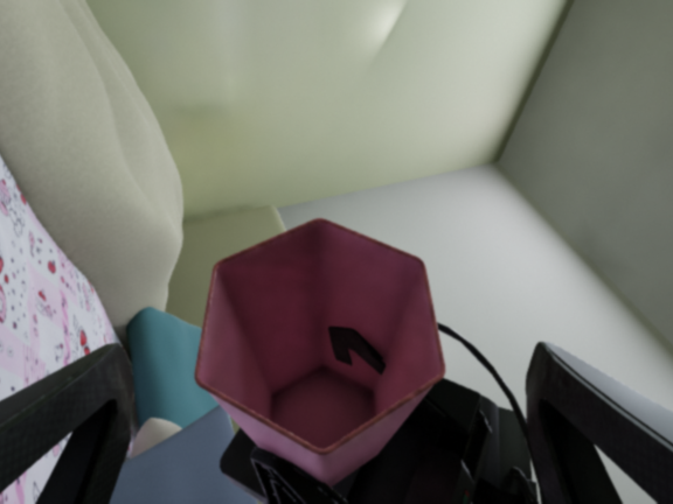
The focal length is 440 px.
* **z offset the spot at (323, 85) from the spot at (459, 403) (centimetres):** 166
* **nearest pick (the cream crumpled blanket located at (104, 211), the pink hexagonal cup located at (251, 342)):** pink hexagonal cup
* **the spot at (111, 280) vs the spot at (210, 445) nearer:** spot at (210, 445)
* **dist the spot at (323, 85) to the spot at (210, 445) (centimetres):** 148
* **sensor-to-spot at (247, 385) distance (centimetres):** 16
* **viewer distance to the spot at (231, 264) (centimetres):** 13
* **the cream crumpled blanket located at (104, 211) to the pink hexagonal cup located at (251, 342) straight line (centimetres):** 87
* **the spot at (82, 207) range from camera (centimetres):** 86
